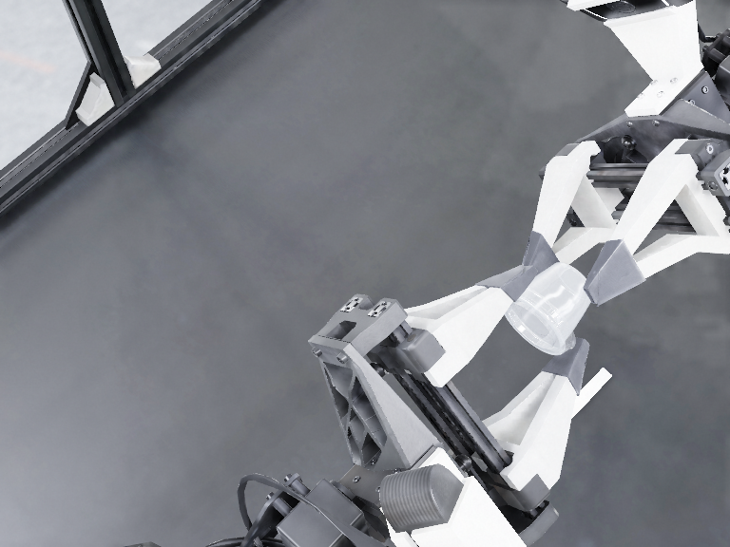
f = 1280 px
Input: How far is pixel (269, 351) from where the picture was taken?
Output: 87.6 cm
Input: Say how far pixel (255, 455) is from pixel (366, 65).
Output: 32.8 cm
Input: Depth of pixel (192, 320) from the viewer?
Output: 89.3 cm
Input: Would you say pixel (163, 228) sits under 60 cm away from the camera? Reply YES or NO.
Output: NO
